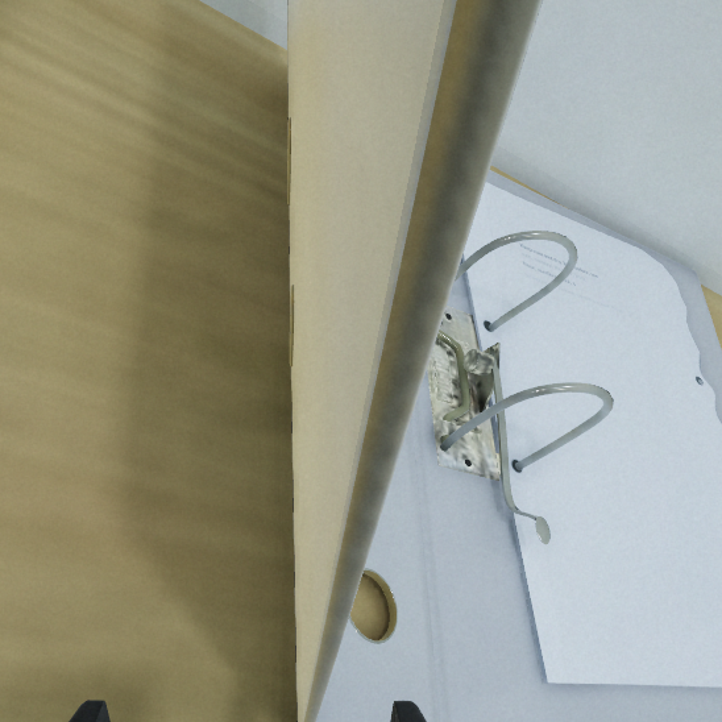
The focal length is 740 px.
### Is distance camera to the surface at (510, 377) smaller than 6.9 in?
Nope.

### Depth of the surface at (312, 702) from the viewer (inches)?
5.4 in.

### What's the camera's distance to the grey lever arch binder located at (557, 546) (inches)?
13.8 in.

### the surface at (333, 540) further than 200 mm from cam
Nope.

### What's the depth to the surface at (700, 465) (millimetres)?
458 mm.

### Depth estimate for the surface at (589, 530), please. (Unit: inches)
14.5 in.

